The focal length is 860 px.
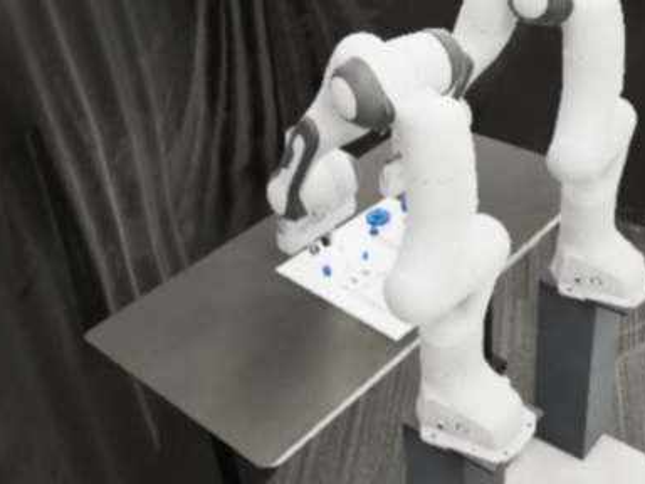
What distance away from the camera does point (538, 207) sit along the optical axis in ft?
6.92

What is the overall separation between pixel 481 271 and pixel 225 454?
858 mm

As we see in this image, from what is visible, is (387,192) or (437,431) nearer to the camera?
(437,431)

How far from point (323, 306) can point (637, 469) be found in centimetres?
88.4

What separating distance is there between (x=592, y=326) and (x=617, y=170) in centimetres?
35.7

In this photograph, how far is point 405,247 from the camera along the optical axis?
1.35 meters

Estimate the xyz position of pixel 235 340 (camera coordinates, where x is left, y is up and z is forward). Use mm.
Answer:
(183, -209, 1840)

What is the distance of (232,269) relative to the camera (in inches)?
80.62

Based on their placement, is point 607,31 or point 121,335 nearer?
point 607,31

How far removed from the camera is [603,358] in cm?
197.2

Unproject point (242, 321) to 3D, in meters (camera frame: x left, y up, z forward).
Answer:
(0.174, -0.174, 1.887)

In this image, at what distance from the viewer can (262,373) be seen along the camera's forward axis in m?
1.75

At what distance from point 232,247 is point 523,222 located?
0.71 meters

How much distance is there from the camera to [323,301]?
1911 millimetres

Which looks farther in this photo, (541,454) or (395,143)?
(541,454)

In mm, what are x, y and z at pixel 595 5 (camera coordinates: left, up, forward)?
(-483, 418, 1508)

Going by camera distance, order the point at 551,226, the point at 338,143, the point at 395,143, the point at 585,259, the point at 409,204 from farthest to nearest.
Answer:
1. the point at 551,226
2. the point at 395,143
3. the point at 585,259
4. the point at 338,143
5. the point at 409,204

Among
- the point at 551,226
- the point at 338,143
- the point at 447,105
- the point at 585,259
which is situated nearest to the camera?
the point at 447,105

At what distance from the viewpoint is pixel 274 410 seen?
5.444 feet

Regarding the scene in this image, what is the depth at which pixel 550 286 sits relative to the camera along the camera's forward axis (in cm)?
185.9

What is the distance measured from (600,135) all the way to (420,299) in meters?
0.55

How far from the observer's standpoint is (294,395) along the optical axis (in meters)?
1.69

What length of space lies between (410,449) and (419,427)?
94 mm
